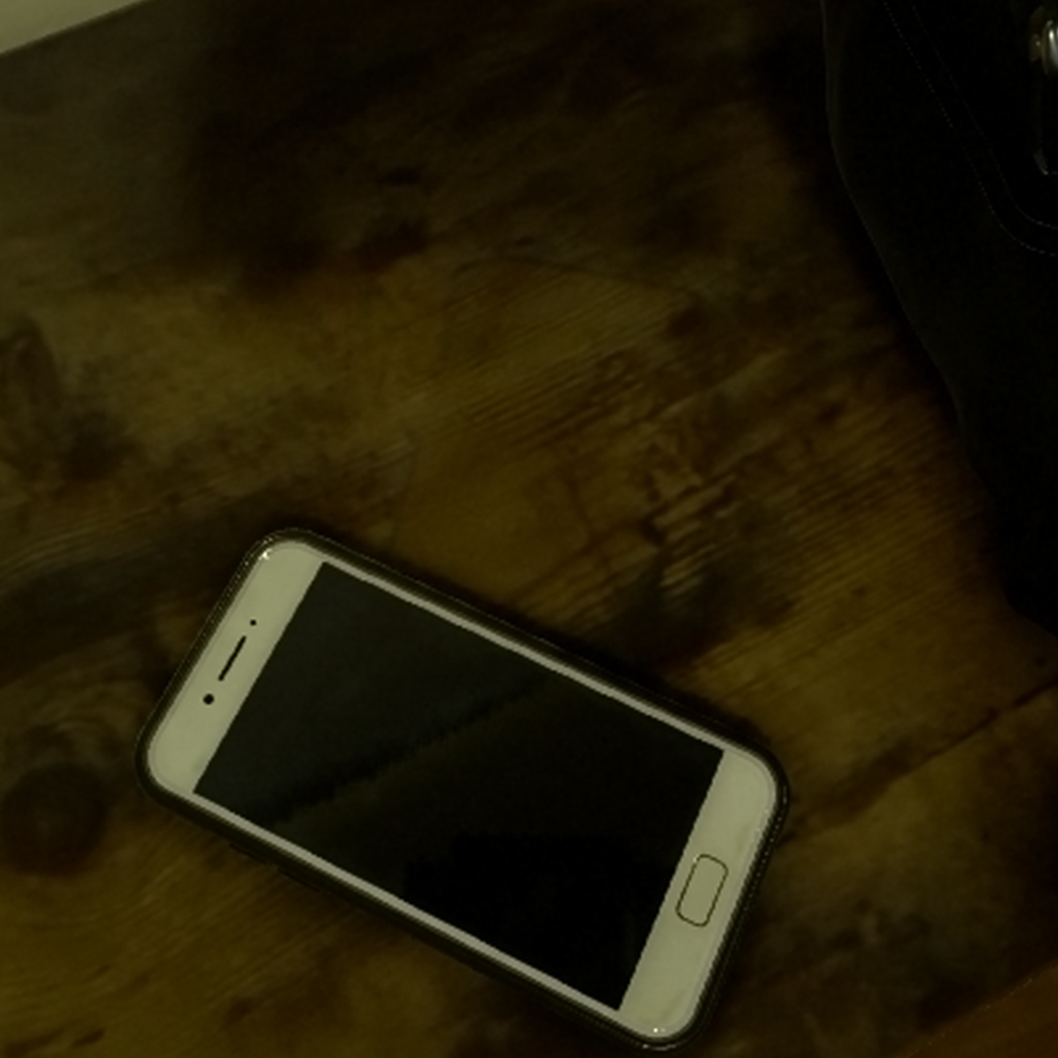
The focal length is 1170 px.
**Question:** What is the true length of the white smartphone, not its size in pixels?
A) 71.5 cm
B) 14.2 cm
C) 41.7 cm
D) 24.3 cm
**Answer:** B) 14.2 cm

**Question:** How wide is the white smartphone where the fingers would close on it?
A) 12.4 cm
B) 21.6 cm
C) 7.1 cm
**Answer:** C) 7.1 cm

